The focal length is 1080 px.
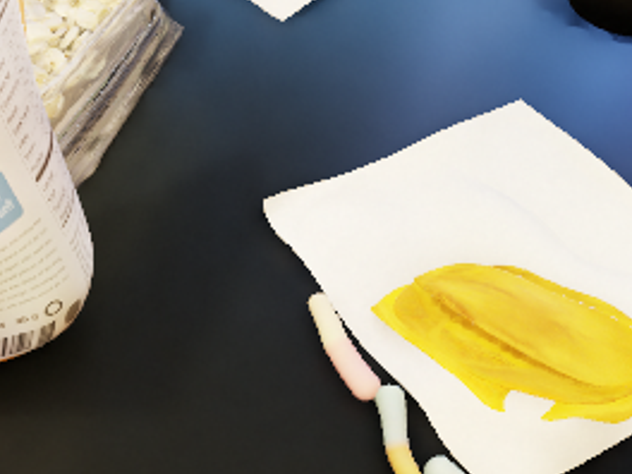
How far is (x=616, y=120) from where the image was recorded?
59.0cm

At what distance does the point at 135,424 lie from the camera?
16.65 inches

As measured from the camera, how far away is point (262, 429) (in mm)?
433

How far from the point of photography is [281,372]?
1.482 feet

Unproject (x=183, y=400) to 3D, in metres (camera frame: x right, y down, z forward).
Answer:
(-0.053, 0.065, 0.434)

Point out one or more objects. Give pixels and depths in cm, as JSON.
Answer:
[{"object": "napkin", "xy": [367, 228], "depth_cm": 49.7}]

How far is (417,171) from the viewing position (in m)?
0.54

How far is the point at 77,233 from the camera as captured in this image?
1.343 feet

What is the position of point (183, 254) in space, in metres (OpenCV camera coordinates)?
(-0.059, 0.008, 0.483)

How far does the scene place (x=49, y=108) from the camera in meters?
0.47

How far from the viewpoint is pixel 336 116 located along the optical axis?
559mm
